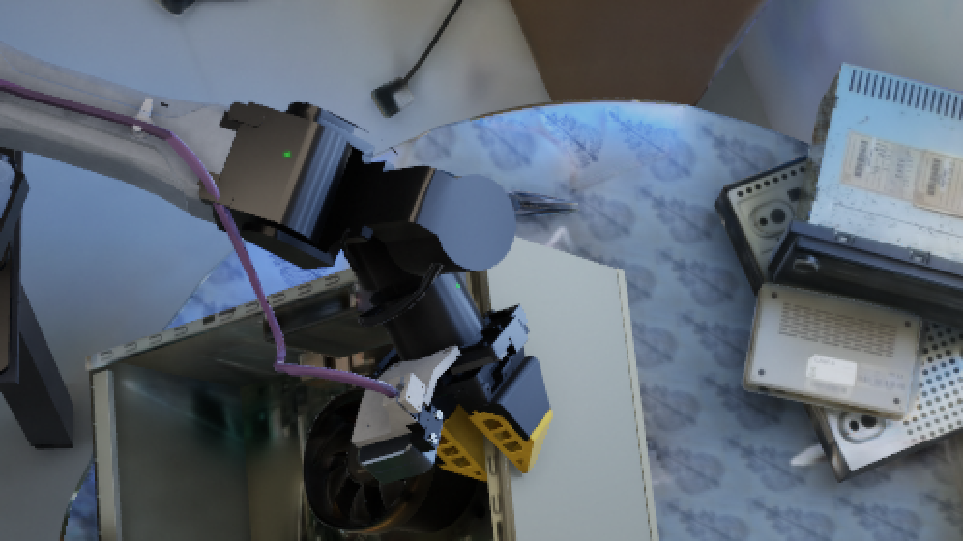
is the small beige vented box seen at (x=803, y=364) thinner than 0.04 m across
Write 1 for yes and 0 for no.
0

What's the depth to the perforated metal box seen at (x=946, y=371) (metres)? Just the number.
1.92

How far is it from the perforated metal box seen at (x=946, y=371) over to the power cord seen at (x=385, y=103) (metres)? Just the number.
0.94

